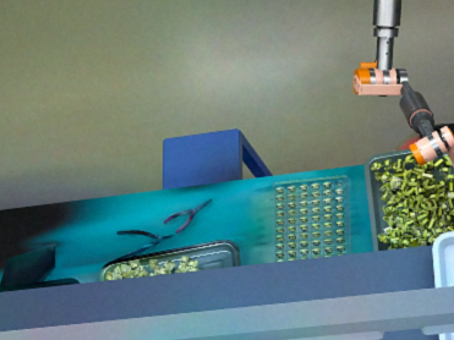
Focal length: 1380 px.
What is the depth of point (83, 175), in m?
4.67
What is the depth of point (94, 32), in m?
4.91
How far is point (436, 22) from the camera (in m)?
4.52
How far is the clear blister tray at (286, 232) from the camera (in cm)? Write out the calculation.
Physical size: about 20.1 cm
Edge pixels: (271, 220), (350, 217)
Size in pixels = sqrt((350 - 271)^2 + (220 - 217)^2) = 79 px
Distance from the camera = focal length * physical size / size in pixels = 1380 * 20.1 / 79 = 351.1 cm
